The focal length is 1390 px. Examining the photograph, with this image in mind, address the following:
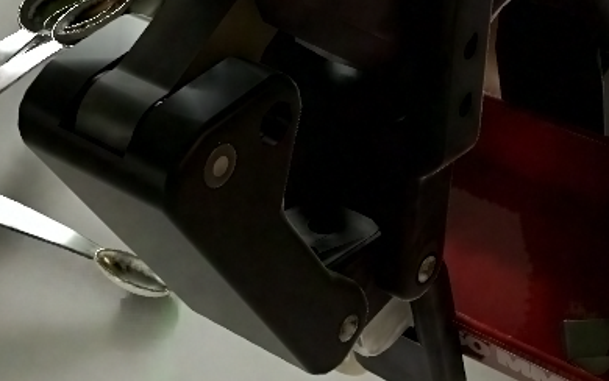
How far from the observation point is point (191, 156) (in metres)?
0.157

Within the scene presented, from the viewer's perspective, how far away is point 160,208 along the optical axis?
0.159 m

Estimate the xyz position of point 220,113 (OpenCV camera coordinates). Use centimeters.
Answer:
(-1.0, -0.9, 15.9)

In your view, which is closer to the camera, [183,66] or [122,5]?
[183,66]

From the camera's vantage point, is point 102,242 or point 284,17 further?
point 102,242

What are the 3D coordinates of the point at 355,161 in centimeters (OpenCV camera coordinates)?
(0.7, -0.4, 20.4)

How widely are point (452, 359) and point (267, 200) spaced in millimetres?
78

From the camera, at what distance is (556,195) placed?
0.876 feet

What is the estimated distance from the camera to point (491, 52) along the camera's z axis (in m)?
0.379

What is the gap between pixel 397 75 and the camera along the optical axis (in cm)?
19.7

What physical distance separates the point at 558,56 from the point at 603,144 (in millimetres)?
19

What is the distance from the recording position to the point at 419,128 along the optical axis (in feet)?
0.632

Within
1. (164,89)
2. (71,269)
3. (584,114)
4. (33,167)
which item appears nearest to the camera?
(164,89)

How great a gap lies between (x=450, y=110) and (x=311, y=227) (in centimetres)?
3.2

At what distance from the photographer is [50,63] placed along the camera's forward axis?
0.558 feet

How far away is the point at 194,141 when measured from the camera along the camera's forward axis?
0.515 feet

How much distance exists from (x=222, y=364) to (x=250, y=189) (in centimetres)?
20.5
